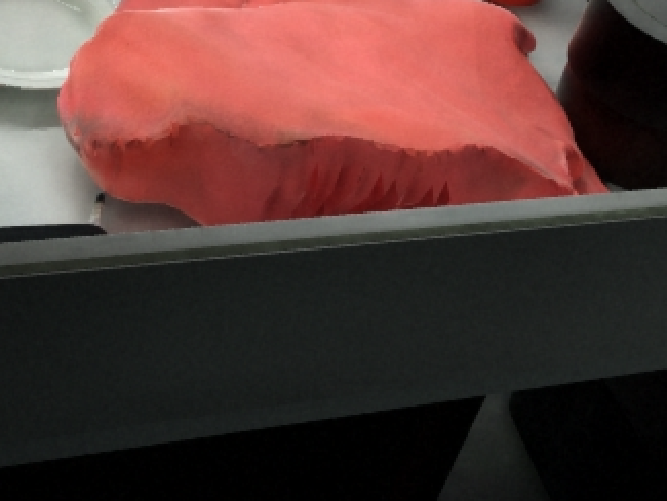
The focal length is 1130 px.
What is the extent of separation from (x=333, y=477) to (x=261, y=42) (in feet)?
0.809

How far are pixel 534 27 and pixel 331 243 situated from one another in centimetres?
42.2

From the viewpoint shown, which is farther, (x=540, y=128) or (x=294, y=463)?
(x=540, y=128)

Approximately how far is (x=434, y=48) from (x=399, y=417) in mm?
218

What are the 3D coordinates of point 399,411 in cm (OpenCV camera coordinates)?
(3.5, 8.7, 61.7)

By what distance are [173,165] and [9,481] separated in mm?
175

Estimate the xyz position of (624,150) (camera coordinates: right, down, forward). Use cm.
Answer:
(17.1, -5.8, 68.6)

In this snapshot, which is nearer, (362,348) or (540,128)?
(362,348)

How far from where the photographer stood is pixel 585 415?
153.1cm

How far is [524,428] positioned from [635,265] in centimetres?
118.9

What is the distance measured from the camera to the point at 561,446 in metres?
1.596

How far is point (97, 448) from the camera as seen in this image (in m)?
0.508

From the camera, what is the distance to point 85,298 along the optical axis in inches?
16.82

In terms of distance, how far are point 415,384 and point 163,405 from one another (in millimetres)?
128

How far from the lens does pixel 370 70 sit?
622 millimetres

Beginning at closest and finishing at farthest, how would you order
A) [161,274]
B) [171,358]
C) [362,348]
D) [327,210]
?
[161,274]
[171,358]
[362,348]
[327,210]

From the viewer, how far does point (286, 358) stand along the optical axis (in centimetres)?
49.8

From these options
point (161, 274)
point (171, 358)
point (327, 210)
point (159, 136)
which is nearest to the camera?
point (161, 274)

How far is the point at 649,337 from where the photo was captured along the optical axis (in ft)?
1.943

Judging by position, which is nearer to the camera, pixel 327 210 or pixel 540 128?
pixel 327 210

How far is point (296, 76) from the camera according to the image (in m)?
0.596

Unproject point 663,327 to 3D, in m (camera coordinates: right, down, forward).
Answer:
(0.167, 0.039, 0.590)

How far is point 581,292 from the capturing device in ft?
1.776
